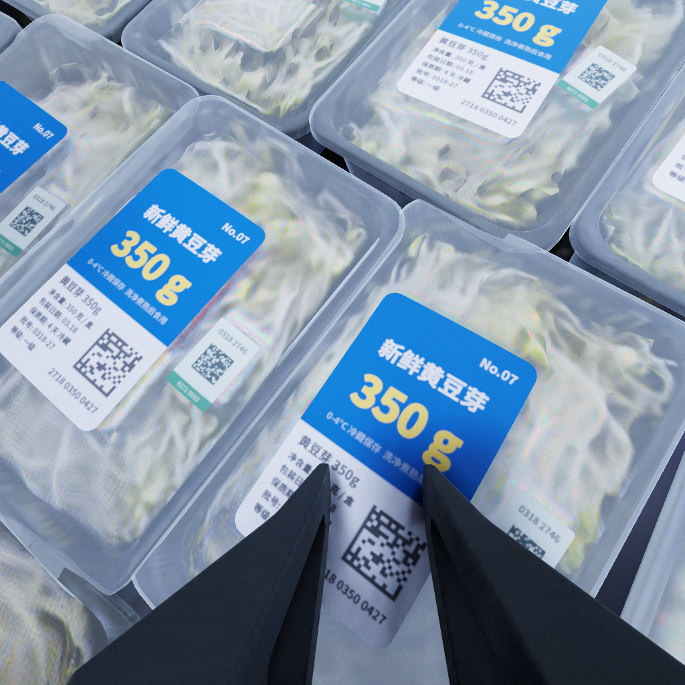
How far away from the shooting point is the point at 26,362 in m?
0.134

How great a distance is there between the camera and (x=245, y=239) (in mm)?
144

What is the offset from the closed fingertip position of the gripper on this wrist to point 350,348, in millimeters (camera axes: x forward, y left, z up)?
(19, 8, 41)

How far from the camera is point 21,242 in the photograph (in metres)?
0.152

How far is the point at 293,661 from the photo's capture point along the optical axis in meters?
0.079

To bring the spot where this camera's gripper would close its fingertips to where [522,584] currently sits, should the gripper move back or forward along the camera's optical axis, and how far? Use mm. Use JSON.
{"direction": "back", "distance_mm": 58}

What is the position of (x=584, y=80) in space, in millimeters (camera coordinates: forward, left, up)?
(153, -105, 113)

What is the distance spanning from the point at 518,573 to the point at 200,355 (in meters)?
0.115

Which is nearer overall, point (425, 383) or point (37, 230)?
point (425, 383)

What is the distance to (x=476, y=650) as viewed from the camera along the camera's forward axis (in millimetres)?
79

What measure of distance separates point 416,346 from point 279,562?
0.278 feet

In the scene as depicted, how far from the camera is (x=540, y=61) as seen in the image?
0.158 metres

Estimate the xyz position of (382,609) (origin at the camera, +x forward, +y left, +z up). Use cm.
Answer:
(10.5, -1.2, -7.8)

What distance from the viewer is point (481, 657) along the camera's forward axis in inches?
3.07

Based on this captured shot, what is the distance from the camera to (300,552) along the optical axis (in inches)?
2.82

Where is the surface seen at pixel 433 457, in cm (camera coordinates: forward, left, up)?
(11.5, -2.9, -3.7)

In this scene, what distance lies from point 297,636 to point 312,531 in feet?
0.082

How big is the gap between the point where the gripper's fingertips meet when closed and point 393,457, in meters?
0.009

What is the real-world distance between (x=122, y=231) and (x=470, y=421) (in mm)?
155

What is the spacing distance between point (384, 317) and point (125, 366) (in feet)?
0.321

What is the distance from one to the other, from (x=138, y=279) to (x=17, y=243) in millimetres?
62

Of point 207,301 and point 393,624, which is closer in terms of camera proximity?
point 393,624

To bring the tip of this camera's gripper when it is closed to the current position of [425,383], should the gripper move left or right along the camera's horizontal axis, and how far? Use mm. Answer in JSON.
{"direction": "right", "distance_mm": 18}

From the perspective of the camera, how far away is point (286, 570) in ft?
0.203

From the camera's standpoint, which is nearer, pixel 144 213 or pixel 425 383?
pixel 425 383

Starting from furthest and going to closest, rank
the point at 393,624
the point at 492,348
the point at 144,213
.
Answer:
the point at 144,213
the point at 492,348
the point at 393,624

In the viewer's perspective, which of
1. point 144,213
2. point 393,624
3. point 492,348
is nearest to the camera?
point 393,624
